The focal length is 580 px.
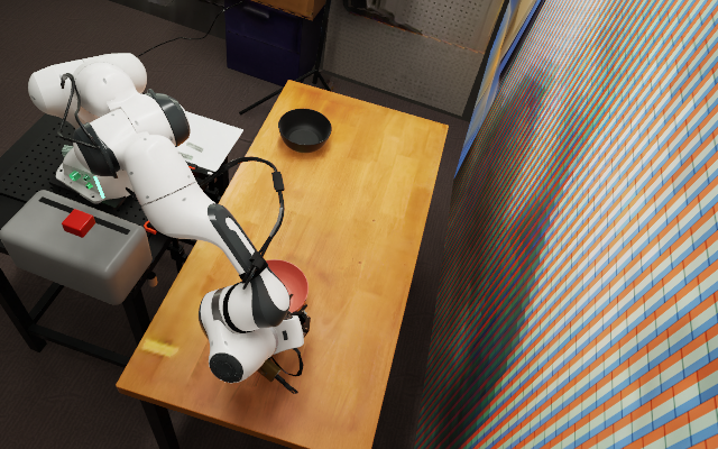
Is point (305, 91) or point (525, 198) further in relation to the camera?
point (305, 91)

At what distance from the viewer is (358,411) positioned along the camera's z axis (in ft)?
4.445

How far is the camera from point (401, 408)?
214.4 centimetres

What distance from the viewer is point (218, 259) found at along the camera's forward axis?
5.102 ft

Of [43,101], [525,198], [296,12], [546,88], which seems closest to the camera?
[43,101]

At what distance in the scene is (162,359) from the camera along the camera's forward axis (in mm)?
1364

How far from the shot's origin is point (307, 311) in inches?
58.97

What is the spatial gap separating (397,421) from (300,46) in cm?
186.1

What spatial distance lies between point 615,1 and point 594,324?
0.849 metres

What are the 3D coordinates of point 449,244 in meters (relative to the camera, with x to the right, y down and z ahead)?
(0.395, 0.086, 2.536)

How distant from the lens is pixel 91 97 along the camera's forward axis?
1.102 m

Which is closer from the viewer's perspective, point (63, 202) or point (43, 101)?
point (43, 101)

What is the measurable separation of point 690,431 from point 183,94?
9.346 ft

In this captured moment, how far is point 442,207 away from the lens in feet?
9.146

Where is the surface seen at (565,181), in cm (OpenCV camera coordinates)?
(46.7, -9.8, 131.0)

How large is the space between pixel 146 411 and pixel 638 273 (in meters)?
1.208

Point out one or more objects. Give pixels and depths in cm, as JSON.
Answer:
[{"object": "black bowl", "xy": [298, 127], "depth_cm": 190.3}]

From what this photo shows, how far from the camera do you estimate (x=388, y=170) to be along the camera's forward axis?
185.2 centimetres
